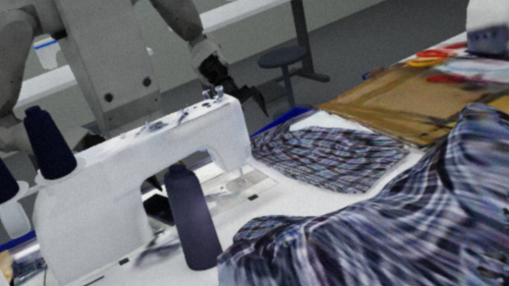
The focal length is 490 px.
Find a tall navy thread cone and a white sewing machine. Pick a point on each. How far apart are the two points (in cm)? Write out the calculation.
Tall navy thread cone: at (197, 253), depth ≈ 102.2 cm
White sewing machine: at (68, 226), depth ≈ 109.2 cm
Gap in the image plane ≈ 29.3 cm
Depth gap = 109.2 - 102.2 = 7.0 cm
Total distance = √(gap in the image plane² + depth gap²) = √(29.3² + 7.0²) = 30.1 cm
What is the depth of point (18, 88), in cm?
148.1
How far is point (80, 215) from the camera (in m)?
1.10
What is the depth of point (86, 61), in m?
1.31
